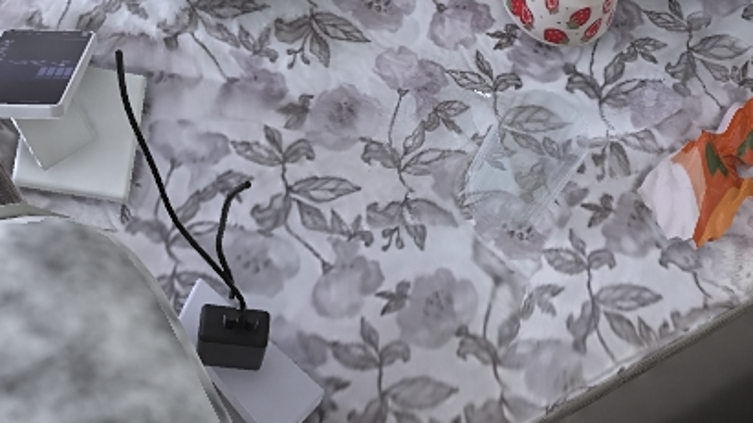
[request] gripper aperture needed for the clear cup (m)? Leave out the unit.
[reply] 0.097
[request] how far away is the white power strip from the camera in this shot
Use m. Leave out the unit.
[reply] 0.999
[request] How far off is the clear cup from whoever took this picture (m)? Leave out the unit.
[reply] 1.040
